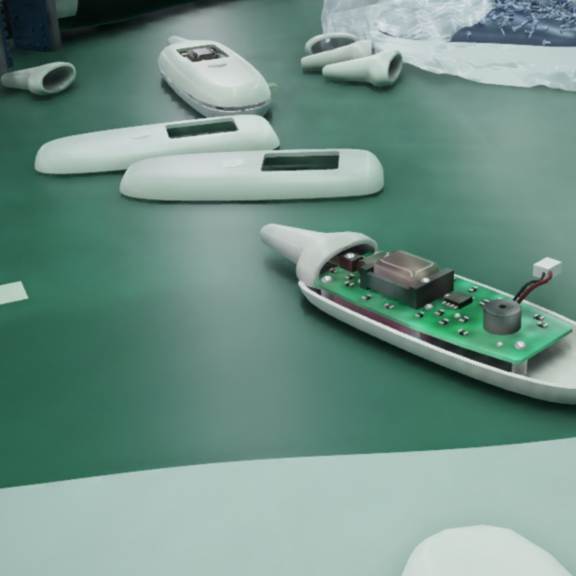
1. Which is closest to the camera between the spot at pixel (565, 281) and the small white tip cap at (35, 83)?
the spot at pixel (565, 281)
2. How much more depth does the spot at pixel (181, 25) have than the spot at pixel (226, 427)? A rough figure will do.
about 0.37 metres
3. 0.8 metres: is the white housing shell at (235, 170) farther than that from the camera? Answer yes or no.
no
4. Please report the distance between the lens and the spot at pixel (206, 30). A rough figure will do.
about 0.62 metres
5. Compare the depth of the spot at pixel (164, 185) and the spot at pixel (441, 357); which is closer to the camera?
the spot at pixel (441, 357)
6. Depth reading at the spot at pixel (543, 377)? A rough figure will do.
about 0.27 metres
